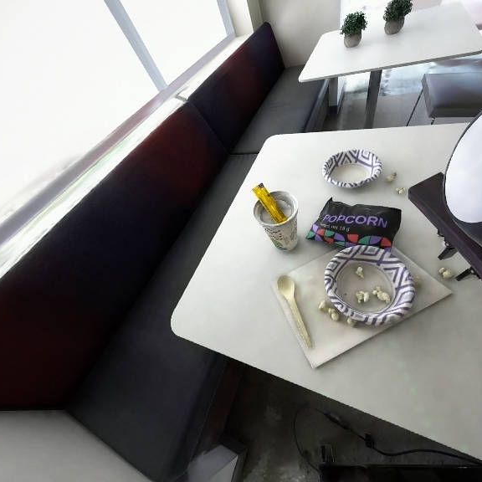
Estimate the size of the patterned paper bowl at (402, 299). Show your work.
Physical size ≈ 14.8 cm
Edges: (342, 312), (397, 257)
Size in pixels = √((397 − 342)² + (312 − 257)²) = 78 px
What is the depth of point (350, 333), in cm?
35.3
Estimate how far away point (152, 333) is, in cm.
73.1
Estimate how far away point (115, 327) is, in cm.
77.0
